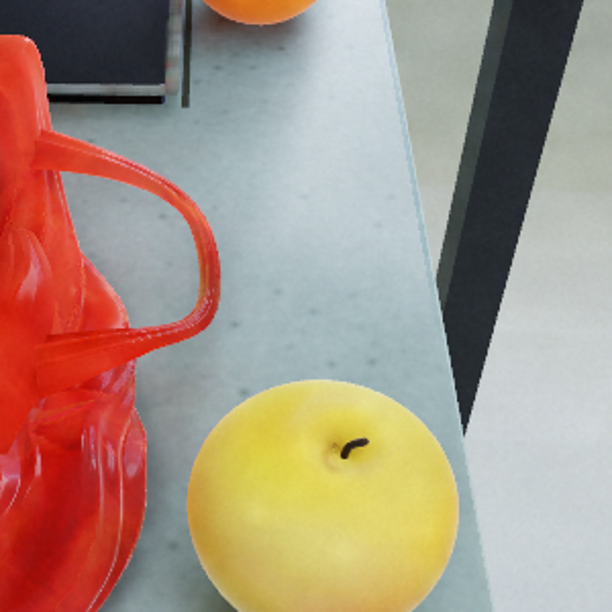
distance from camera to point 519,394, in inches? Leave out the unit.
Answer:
58.5
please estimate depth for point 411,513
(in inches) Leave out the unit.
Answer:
13.2
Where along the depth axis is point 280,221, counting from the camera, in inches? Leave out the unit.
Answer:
20.0
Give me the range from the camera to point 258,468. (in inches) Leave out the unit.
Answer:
13.2
